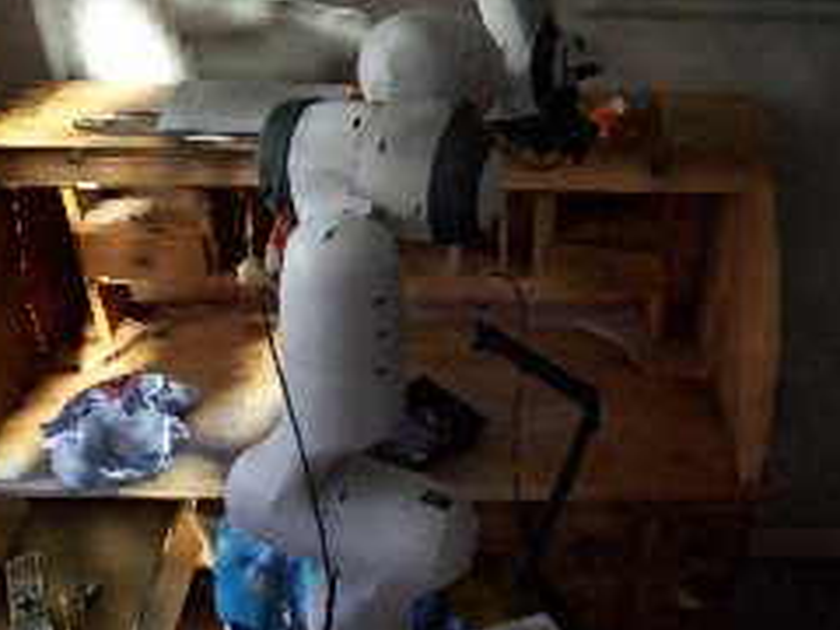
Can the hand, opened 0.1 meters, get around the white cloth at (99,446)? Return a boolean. False
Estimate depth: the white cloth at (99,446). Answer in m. Somewhere near 1.52 meters.
